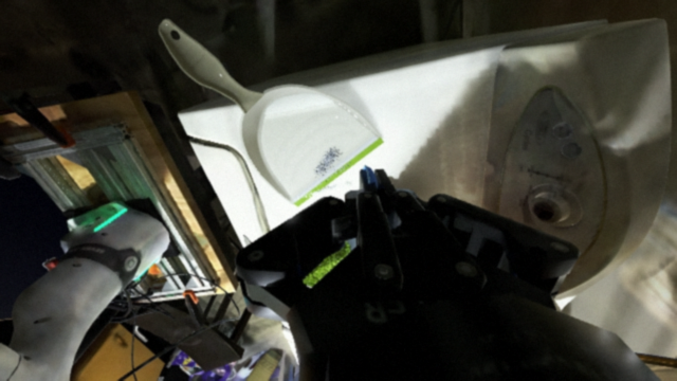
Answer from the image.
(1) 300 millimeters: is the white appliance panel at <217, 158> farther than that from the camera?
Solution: Yep.
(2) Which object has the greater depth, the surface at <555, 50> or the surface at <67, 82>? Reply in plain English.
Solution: It would be the surface at <67, 82>.
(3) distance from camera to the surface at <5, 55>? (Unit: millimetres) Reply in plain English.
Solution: Approximately 1140 millimeters.
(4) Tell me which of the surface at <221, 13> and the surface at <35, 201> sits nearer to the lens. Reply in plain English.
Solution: The surface at <35, 201>, I think.
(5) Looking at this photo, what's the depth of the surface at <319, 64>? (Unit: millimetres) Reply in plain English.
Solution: Roughly 1163 millimeters from the viewpoint.
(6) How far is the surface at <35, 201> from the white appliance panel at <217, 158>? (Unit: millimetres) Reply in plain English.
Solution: It's about 544 millimeters.
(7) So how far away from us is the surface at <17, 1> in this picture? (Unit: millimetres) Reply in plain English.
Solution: That's 1044 millimeters.
